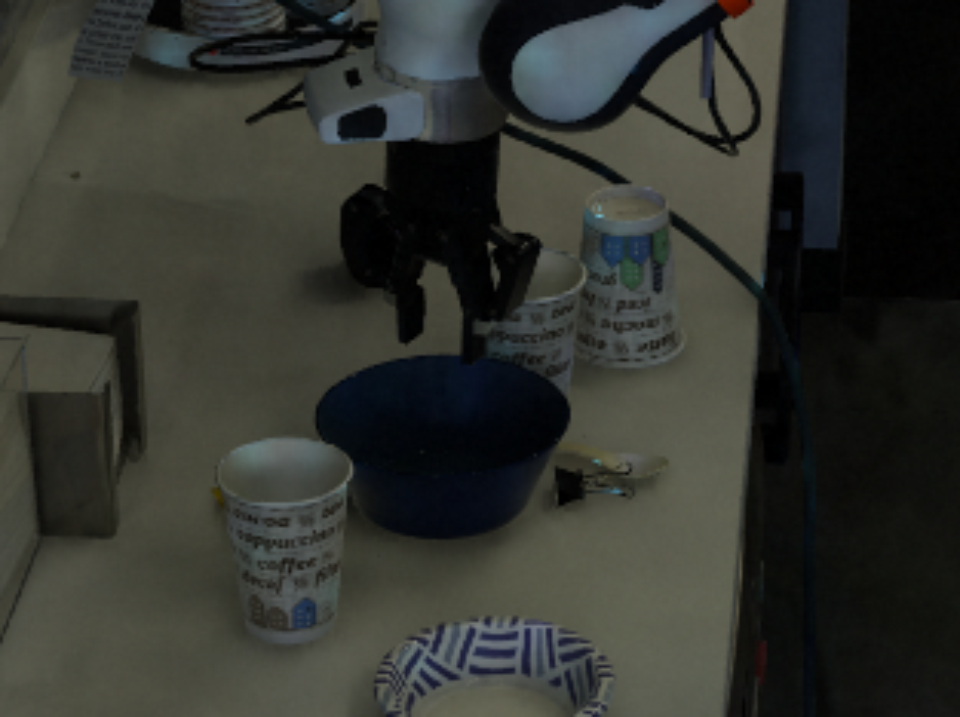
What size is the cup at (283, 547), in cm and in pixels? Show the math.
True span ≈ 13.4 cm
Endpoints: (283, 438), (283, 643)
Apparent span = 643 - 438 = 205 px
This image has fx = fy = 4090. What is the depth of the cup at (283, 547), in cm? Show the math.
Distance from the camera = focal length * true span / apparent span = 4090 * 13.4 / 205 = 267.3 cm
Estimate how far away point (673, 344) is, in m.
3.011
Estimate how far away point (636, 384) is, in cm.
297.6
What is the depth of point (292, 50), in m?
3.453
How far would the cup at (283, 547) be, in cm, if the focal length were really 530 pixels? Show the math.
Distance from the camera = focal length * true span / apparent span = 530 * 13.4 / 205 = 34.6 cm
